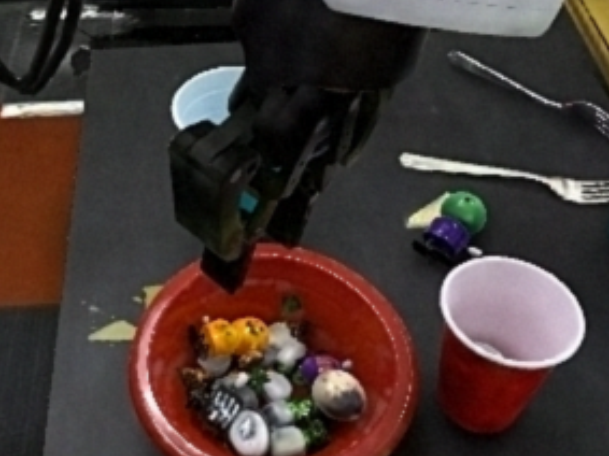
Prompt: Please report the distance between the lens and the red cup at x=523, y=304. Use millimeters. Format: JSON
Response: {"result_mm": 538}

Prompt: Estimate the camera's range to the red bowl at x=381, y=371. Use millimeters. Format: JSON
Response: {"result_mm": 538}

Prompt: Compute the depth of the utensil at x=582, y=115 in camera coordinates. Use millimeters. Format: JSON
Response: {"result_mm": 764}

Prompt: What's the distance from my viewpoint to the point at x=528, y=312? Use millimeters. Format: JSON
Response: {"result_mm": 539}

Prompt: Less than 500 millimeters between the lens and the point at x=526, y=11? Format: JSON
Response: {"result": true}

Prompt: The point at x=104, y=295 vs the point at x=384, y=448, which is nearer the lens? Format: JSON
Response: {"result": "point at x=384, y=448"}

